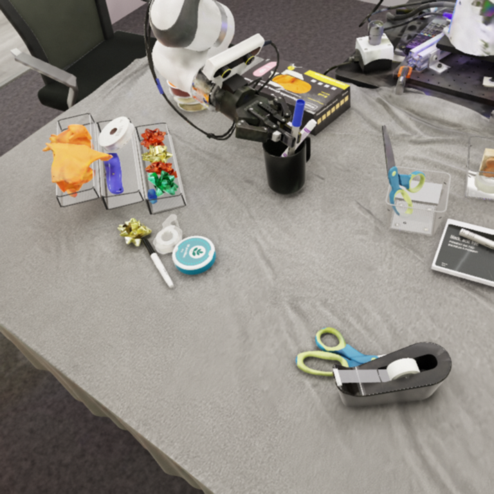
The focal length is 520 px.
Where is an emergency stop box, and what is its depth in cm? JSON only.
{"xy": [370, 56], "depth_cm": 124.7}
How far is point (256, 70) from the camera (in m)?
1.242
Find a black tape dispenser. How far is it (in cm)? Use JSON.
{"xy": [433, 371], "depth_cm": 70.0}
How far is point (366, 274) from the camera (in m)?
0.891
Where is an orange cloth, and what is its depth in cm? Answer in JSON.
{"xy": [69, 153], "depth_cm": 98.5}
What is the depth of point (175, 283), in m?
0.926
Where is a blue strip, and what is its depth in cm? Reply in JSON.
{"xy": [114, 164], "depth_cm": 107.6}
